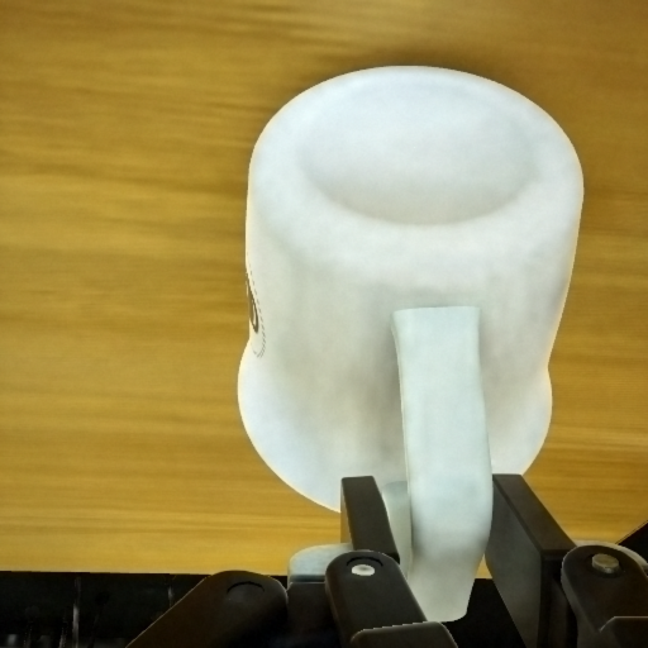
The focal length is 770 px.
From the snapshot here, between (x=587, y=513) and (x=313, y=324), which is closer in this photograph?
(x=313, y=324)

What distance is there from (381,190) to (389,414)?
52 millimetres

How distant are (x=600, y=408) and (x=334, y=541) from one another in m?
0.222

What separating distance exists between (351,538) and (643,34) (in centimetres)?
14.4

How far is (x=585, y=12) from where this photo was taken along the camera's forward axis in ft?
0.612

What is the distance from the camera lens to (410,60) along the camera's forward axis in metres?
0.197

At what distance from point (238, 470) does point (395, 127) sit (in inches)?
10.73

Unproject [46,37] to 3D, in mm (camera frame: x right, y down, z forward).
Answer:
(-68, -70, 189)

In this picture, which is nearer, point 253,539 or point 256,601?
point 256,601

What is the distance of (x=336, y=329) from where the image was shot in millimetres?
165

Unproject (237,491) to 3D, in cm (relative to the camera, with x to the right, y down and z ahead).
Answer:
(-4.9, 9.5, 43.8)

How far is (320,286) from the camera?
6.28 inches

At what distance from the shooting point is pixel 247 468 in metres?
0.411

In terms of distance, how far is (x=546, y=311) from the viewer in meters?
0.172

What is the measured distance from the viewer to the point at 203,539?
0.506 metres

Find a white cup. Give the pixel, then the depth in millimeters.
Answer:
(390, 203), 160 millimeters

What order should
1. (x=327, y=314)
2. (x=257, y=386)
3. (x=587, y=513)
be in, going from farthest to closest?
(x=587, y=513) → (x=257, y=386) → (x=327, y=314)

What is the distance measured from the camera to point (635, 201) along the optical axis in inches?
9.58
